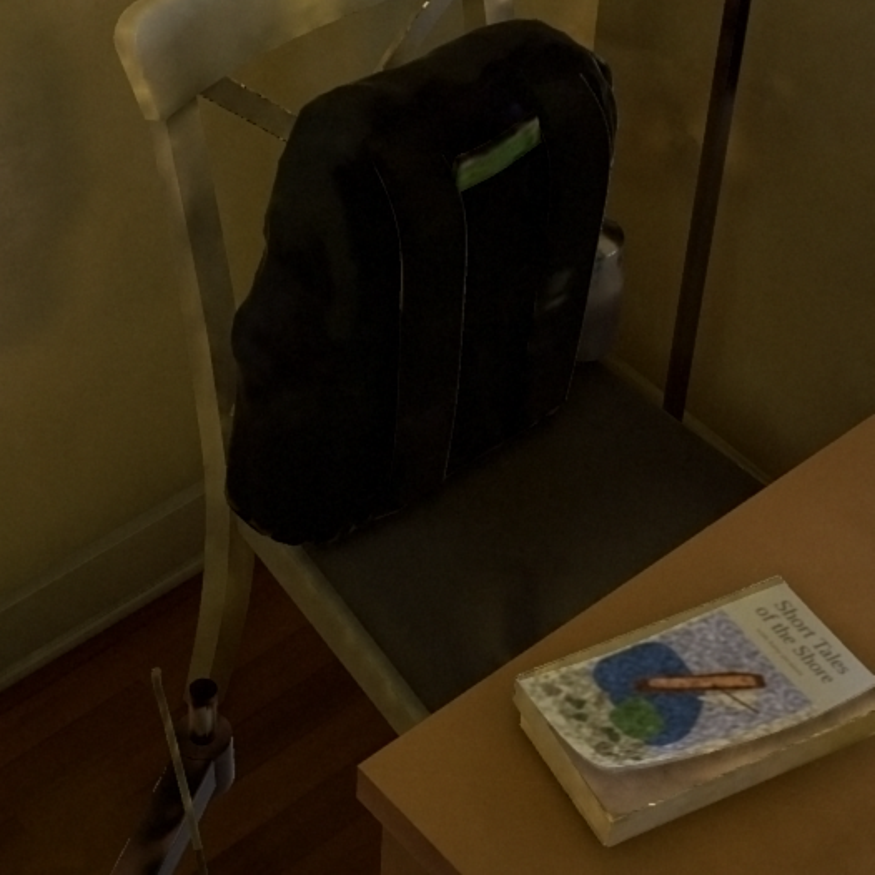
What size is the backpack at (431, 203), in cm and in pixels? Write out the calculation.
Actual size ≈ 38.4 cm
Endpoints: (419, 495), (439, 46)
Apparent size = √((439 - 419)² + (495 - 46)²) = 449 px
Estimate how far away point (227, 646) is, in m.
2.191
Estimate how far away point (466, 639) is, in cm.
178.4
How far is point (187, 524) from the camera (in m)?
2.409
